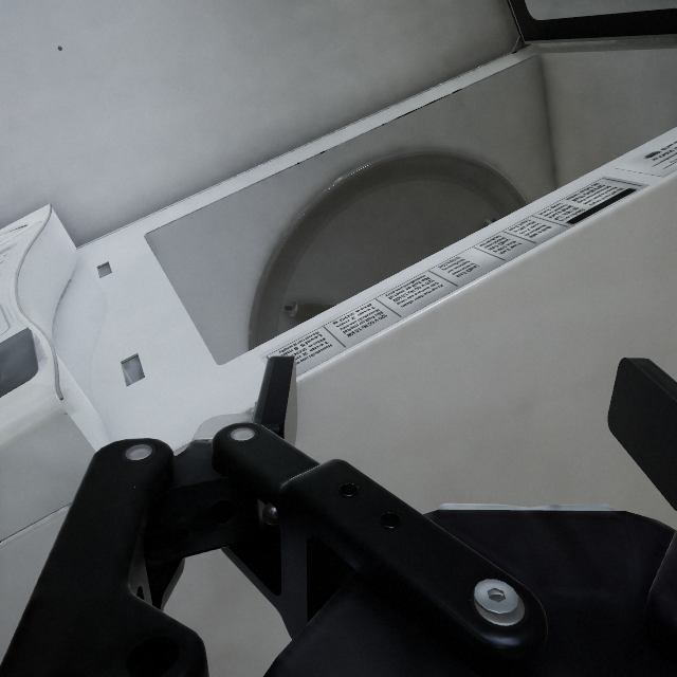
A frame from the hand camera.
Camera distance of the spot at <309, 378> in centimeters? Just the number.
20.3
The spot at <288, 333> — depth in centimeters? Just the number.
23.2
how far the spot at <309, 378> from the spot at <78, 626>
In centimeters, please. Just the number.
13.4
closer one? the spot at <334, 325> / the spot at <78, 626>
spot at <78, 626>
Say the depth of the spot at <183, 671>. In centimeters, please. Just the number.
6.7
Measure the spot at <231, 395> to the spot at <183, 671>, straight line. In centimeters, please. Just the number.
14.4
